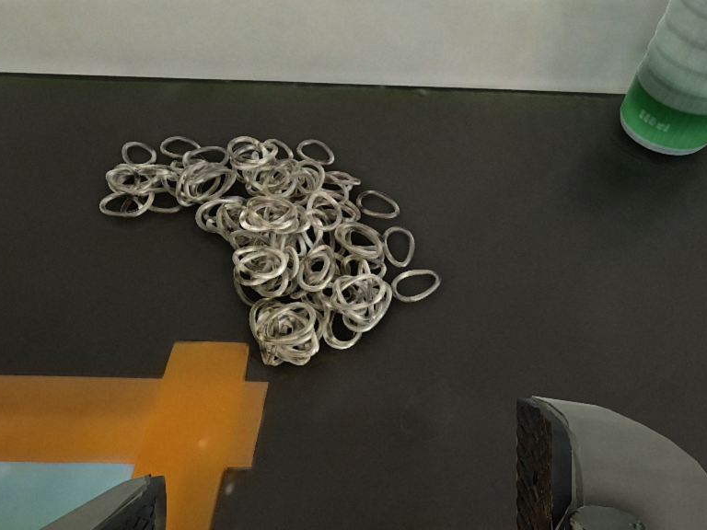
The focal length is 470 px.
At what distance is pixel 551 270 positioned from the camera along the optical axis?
27.4 centimetres

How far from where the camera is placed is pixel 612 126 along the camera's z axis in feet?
1.107

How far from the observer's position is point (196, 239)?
30.8cm

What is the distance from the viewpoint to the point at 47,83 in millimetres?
409

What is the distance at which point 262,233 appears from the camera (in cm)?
27.5

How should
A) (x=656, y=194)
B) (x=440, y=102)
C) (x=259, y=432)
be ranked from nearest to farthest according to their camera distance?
(x=259, y=432), (x=656, y=194), (x=440, y=102)

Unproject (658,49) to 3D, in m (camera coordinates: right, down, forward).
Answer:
(0.187, -0.132, 0.273)

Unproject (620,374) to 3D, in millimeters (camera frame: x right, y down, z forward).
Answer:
(141, 58, 237)

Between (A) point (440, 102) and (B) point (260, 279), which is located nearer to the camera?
(B) point (260, 279)

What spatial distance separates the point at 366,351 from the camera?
25.7cm

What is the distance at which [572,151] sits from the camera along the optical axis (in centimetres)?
32.6

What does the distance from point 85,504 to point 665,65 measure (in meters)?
0.341

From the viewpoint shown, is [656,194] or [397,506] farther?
[656,194]

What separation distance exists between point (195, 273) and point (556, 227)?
0.739 ft

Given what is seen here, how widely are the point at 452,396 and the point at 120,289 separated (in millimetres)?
201

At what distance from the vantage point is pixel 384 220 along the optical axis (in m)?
0.305

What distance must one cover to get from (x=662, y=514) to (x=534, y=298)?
224 mm

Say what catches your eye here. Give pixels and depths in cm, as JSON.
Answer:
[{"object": "translucent green-capped bottle", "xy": [706, 79], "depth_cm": 25.8}]
